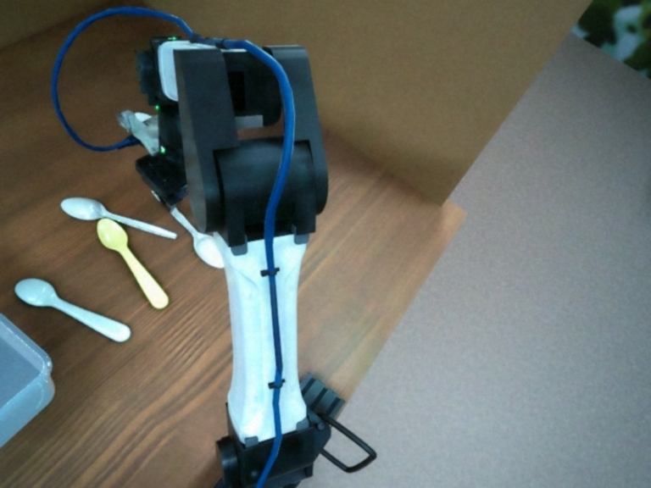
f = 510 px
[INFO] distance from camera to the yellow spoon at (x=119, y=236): 728 mm
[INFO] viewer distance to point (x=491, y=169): 2139 mm
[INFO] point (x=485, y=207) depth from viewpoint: 2010 mm
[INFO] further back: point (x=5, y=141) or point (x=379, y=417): Point (x=379, y=417)
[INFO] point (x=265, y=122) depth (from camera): 396 mm
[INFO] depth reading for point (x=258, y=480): 463 mm
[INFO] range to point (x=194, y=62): 334 mm
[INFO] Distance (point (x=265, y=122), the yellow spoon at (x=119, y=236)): 422 mm
